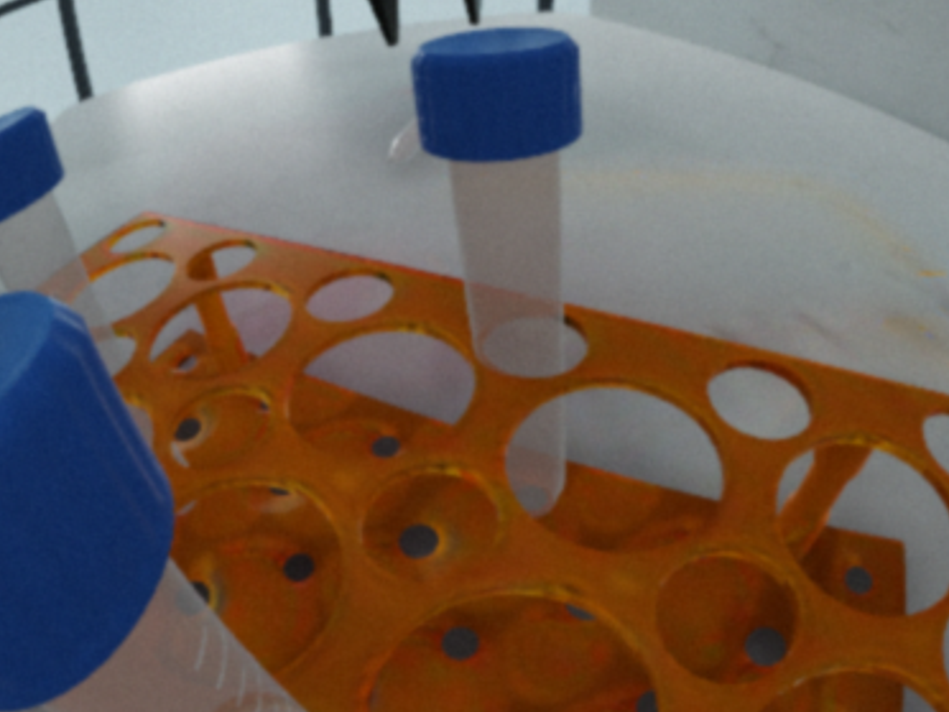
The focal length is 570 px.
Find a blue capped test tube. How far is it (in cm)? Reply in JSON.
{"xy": [508, 261], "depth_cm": 7.6}
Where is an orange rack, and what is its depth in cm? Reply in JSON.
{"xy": [371, 598], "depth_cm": 5.9}
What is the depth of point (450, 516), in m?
0.12
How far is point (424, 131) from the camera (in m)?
0.07
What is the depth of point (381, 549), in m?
0.11
